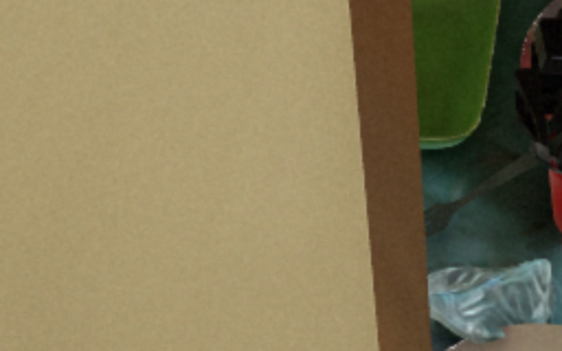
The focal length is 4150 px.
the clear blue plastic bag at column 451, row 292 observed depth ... 11.1ft
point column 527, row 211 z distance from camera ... 11.4ft
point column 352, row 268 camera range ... 9.4ft
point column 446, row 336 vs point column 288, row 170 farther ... Point column 446, row 336
